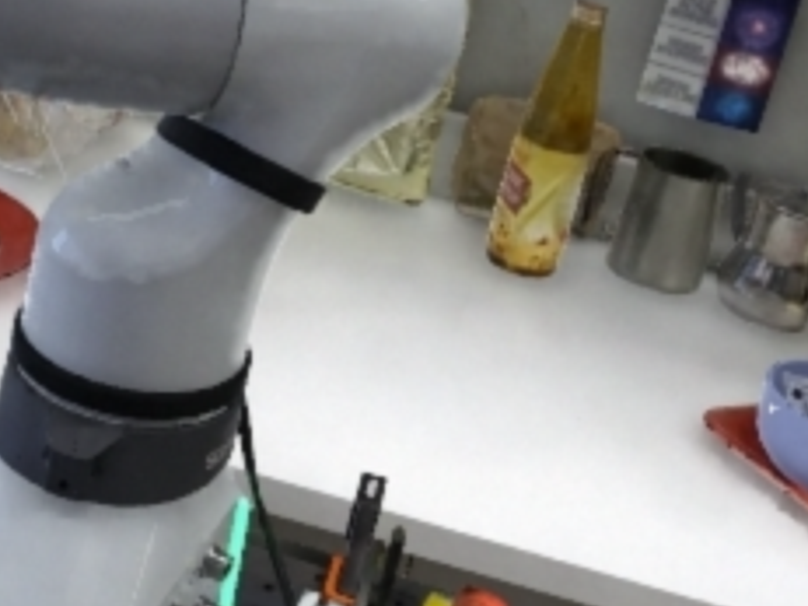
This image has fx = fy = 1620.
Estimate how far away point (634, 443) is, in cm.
132.0
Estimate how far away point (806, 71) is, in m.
1.662
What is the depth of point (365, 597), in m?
0.888
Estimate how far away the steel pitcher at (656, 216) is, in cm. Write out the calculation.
Actual size ≈ 9.2 cm
Opposite edges: (623, 208), (712, 232)
Size in the image = √((712 - 623)² + (232 - 208)²) = 92 px
Depth = focal length × actual size / size in the image = 1620 × 9.2 / 92 = 162.0 cm
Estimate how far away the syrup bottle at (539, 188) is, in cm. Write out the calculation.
Actual size ≈ 24.7 cm
Opposite edges: (516, 276), (583, 31)
Size in the image = √((583 - 516)² + (276 - 31)²) = 254 px
Depth = focal length × actual size / size in the image = 1620 × 24.7 / 254 = 157.5 cm
